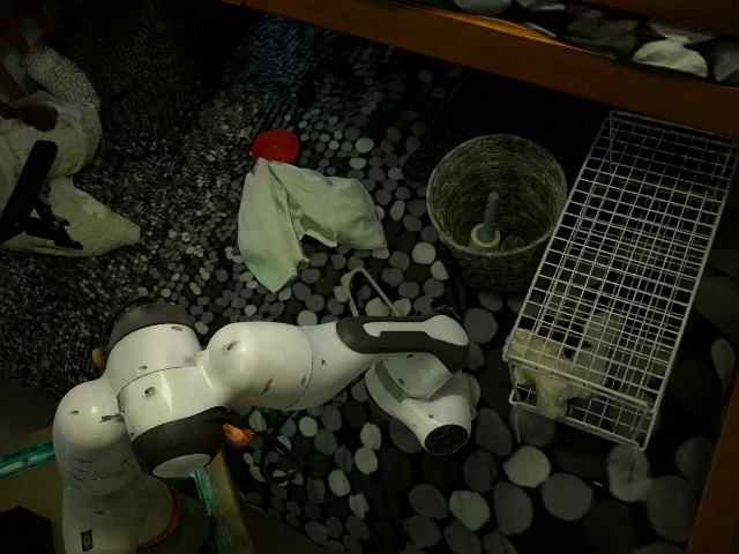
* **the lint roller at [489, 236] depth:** 166cm.
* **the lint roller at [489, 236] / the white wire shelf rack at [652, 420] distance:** 51cm.
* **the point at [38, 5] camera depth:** 224cm.
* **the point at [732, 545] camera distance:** 128cm.
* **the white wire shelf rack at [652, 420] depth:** 137cm.
